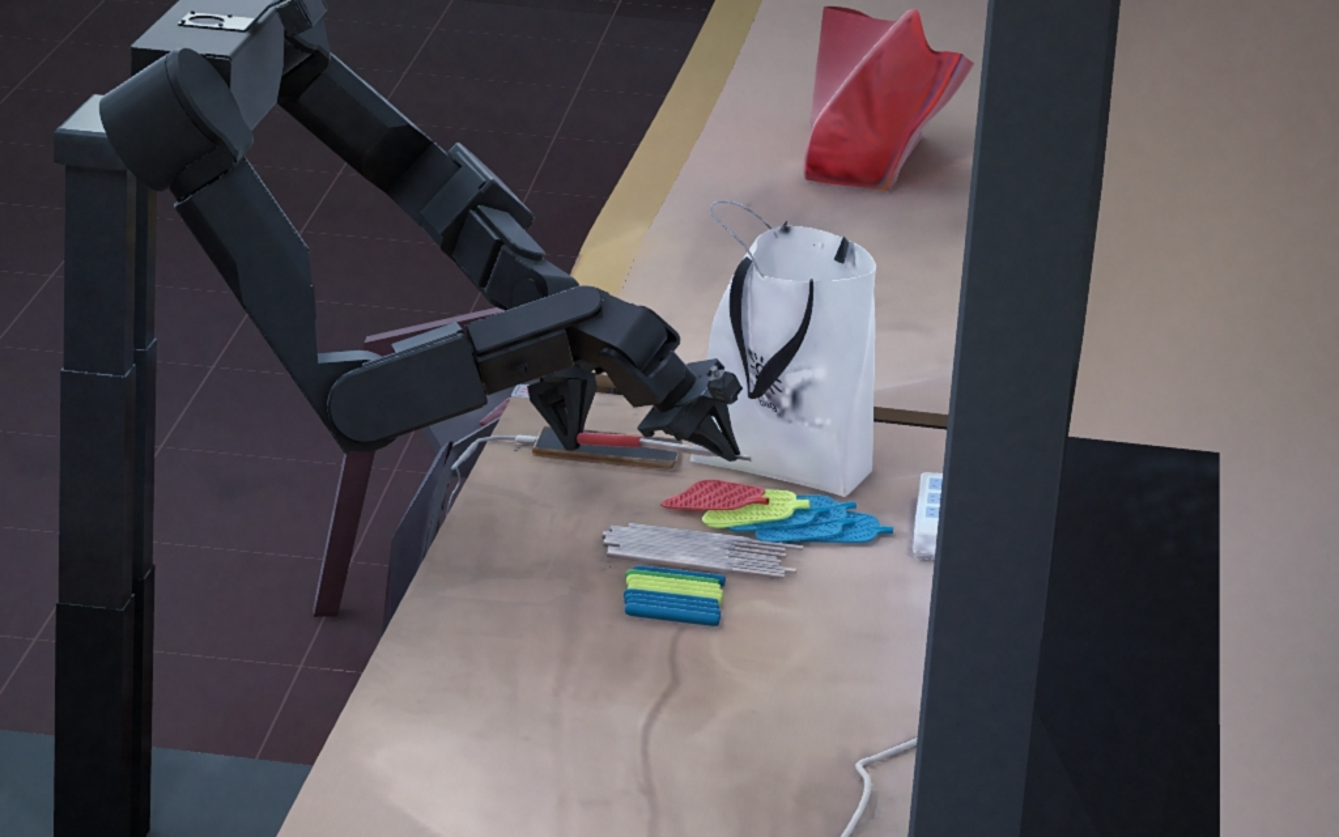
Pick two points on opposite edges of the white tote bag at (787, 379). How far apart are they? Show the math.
Real size ≈ 31.2 cm
Edge pixels: (780, 479), (799, 226)
Size in the image = √((799 − 780)² + (479 − 226)²) = 254 px
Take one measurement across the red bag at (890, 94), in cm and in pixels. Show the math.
Real size ≈ 25.3 cm
Edge pixels: (878, 189), (900, 17)
Size in the image = √((900 − 878)² + (189 − 17)²) = 173 px
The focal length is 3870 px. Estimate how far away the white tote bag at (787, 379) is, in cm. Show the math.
Depth = focal length × real size / size in the image = 3870 × 31.2 / 254 = 475.4 cm
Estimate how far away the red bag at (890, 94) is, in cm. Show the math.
Depth = focal length × real size / size in the image = 3870 × 25.3 / 173 = 566.0 cm
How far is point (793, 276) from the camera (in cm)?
462.2
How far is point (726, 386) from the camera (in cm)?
412.6
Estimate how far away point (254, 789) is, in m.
4.842
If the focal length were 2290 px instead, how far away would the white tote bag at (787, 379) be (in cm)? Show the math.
Depth = focal length × real size / size in the image = 2290 × 31.2 / 254 = 281.3 cm
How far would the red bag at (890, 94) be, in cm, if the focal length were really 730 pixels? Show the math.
Depth = focal length × real size / size in the image = 730 × 25.3 / 173 = 106.8 cm
